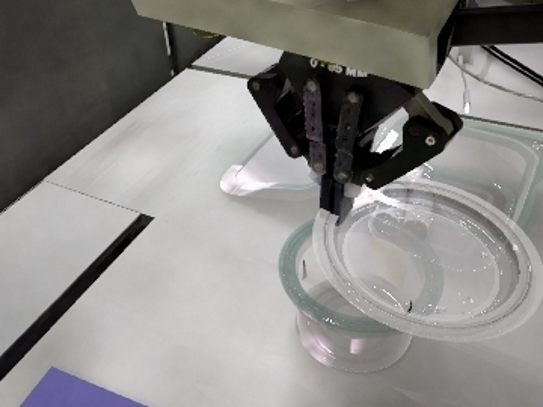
1. So how far away from us is the round lid at 398,246 in this picture?
A: 0.508 m
B: 0.336 m
B
2. So how far away from us is pixel 130,270 in this picture?
A: 0.270 m
B: 0.506 m
C: 0.144 m
D: 0.951 m
B
3. So how far away from us is pixel 323,14 in this picture?
A: 0.102 m
B: 0.161 m
C: 0.064 m
D: 0.255 m
B
4. So how far away from us is pixel 211,174 in this picture?
A: 0.621 m
B: 1.018 m
A
5. So how far away from us is pixel 2,333 in this picture?
A: 0.453 m
B: 1.561 m
C: 0.840 m
D: 0.244 m
A
6. So how far away from us is pixel 246,270 in this picture?
A: 0.503 m
B: 0.355 m
C: 0.177 m
D: 0.251 m
A
7. Pixel 251,119 — depth?
A: 0.196 m
B: 0.713 m
C: 0.374 m
D: 1.362 m
B
8. What's the distance from my viewpoint to pixel 323,166?
A: 0.633 m
B: 0.318 m
C: 2.504 m
D: 1.259 m
B
